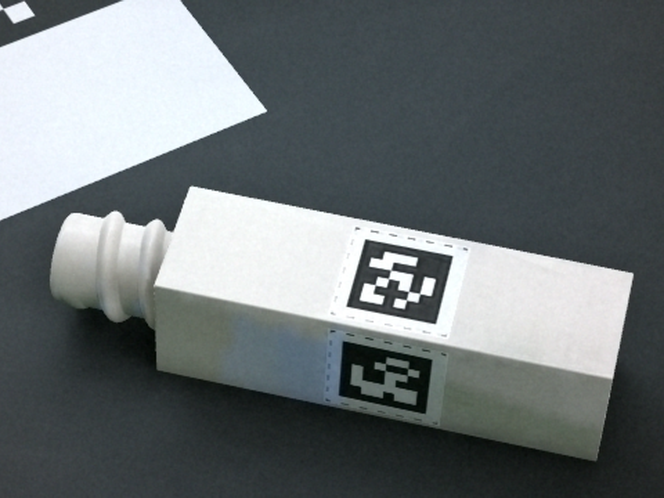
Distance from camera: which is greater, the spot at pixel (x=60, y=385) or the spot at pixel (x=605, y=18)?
spot at pixel (x=605, y=18)

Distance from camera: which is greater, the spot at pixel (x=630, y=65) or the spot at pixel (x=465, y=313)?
spot at pixel (x=630, y=65)

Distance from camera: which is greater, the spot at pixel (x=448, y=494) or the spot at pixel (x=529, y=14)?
spot at pixel (x=529, y=14)

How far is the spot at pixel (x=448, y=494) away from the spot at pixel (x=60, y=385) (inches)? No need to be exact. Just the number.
4

